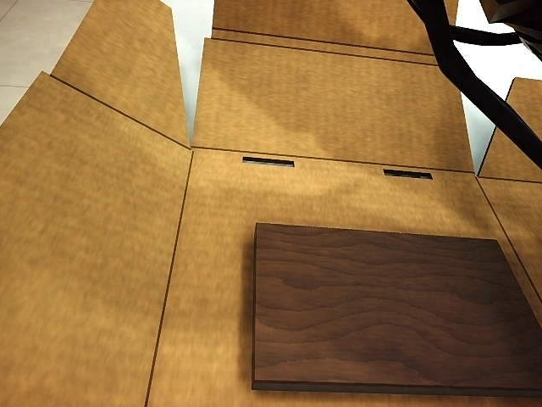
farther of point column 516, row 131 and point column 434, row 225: point column 434, row 225
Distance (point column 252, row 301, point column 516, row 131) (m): 0.101
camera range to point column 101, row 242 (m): 0.137
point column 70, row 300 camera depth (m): 0.120
